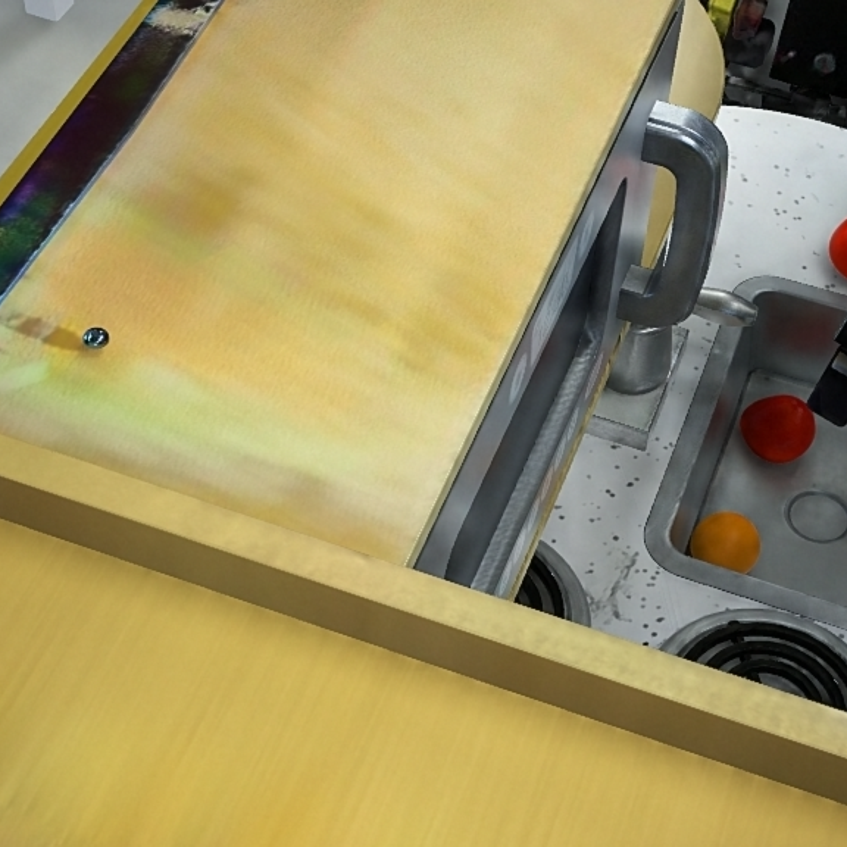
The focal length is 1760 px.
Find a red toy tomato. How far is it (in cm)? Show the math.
Location: (788, 418)
Edge pixels: (764, 398), (795, 460)
Apparent size = sqrt((795 - 764)^2 + (460 - 398)^2) = 69 px
True size: about 4.4 cm
Depth = focal length * true size / apparent size = 1760 * 4.4 / 69 = 112.2 cm
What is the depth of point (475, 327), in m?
0.529
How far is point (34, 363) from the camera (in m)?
0.510
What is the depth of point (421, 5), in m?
0.626
